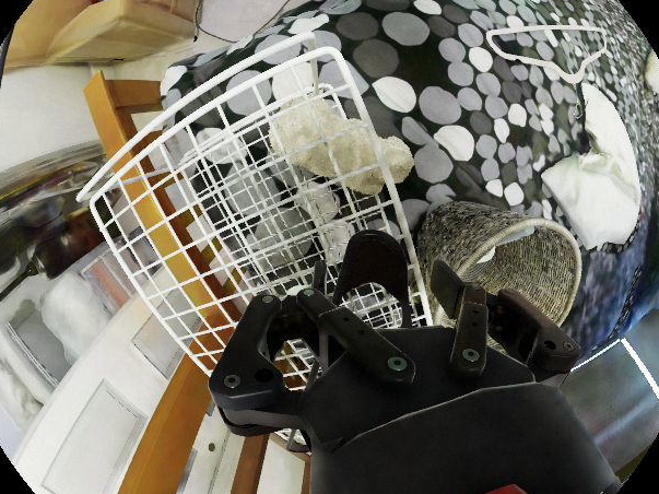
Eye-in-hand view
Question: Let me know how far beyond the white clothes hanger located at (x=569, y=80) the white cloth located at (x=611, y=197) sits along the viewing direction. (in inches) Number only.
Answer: 3

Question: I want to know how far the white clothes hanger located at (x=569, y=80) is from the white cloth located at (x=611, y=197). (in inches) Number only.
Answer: 13

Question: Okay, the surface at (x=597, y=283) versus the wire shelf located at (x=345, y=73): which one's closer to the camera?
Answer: wire shelf located at (x=345, y=73)

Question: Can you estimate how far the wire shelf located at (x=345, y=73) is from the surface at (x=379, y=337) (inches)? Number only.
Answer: 6

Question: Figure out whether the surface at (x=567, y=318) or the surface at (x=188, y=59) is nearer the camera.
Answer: surface at (x=188, y=59)

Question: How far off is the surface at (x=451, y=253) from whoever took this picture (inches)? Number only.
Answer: 13

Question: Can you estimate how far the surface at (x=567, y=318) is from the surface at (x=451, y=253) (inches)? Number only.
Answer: 32

